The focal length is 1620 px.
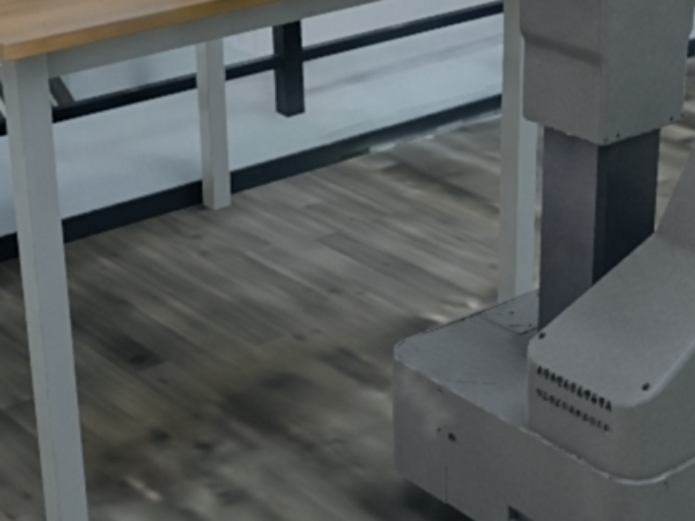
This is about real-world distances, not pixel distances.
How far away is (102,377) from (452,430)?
810mm

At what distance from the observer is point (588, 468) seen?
2.050 m

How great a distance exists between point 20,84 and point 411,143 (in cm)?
191.6

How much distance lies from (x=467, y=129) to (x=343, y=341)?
3.834 ft

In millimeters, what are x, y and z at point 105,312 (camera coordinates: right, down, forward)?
(-454, 98, 3066)

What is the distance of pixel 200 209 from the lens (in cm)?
352.2

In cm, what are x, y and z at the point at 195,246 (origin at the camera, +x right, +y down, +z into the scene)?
(-31.1, -2.8, 334.0)

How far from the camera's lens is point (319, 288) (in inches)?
123.84

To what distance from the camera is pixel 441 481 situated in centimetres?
231.5

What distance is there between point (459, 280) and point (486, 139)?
81.4cm

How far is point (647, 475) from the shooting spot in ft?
6.610

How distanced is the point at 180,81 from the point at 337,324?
2.728 feet

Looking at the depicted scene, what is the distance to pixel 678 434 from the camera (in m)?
2.023

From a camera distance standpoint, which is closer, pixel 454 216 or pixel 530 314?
pixel 530 314

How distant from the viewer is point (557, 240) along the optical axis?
226.5 centimetres

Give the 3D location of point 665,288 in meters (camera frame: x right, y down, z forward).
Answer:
(0.406, 0.036, 2.066)

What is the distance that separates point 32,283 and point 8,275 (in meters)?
1.086

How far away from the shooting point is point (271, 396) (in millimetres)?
2759

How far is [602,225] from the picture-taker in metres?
2.195

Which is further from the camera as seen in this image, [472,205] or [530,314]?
[472,205]
